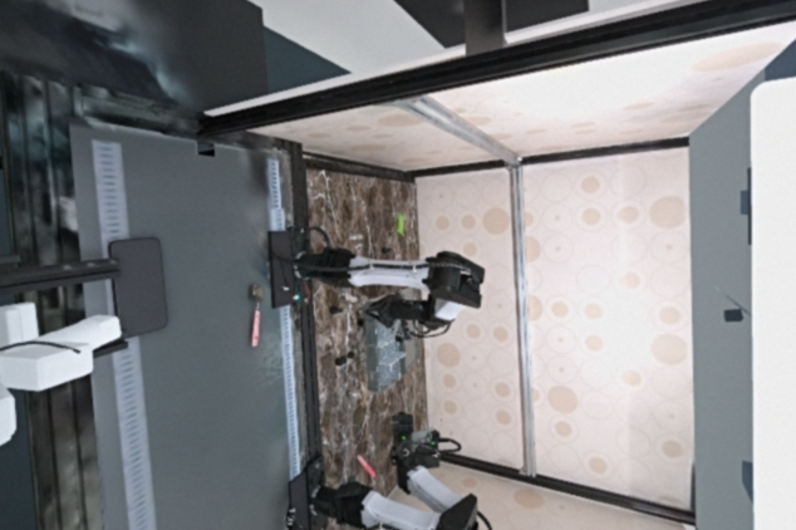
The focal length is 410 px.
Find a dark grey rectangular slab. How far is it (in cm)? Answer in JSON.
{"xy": [148, 279], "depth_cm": 68.7}
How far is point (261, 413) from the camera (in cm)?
91.4
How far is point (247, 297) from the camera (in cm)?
88.7
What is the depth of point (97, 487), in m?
0.622
